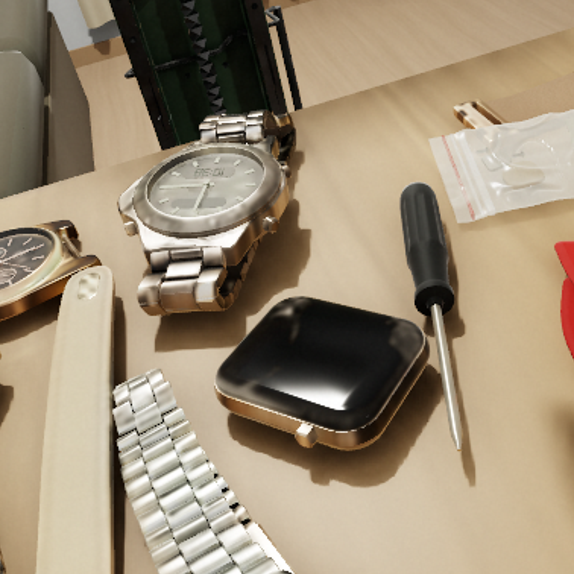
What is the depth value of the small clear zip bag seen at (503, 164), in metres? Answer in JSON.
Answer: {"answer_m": 0.217}
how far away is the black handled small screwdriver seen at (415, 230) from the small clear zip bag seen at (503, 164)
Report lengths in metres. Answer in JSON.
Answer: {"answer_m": 0.042}
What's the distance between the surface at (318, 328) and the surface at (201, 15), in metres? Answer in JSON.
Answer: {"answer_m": 0.685}
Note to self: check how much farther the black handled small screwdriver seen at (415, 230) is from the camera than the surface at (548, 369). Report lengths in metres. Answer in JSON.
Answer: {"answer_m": 0.032}
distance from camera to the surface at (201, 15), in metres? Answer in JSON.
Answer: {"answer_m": 0.791}
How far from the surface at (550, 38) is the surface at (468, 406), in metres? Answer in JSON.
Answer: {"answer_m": 0.189}
